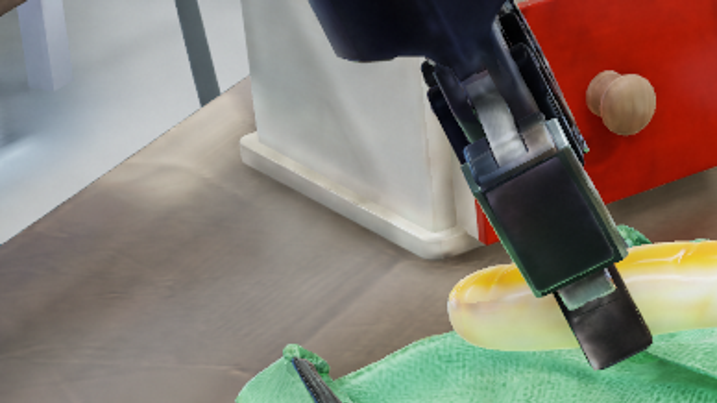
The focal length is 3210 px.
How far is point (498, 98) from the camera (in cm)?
95.6
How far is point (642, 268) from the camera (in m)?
1.019
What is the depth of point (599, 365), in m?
1.017
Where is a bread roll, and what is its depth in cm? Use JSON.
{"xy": [690, 285], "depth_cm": 101.7}
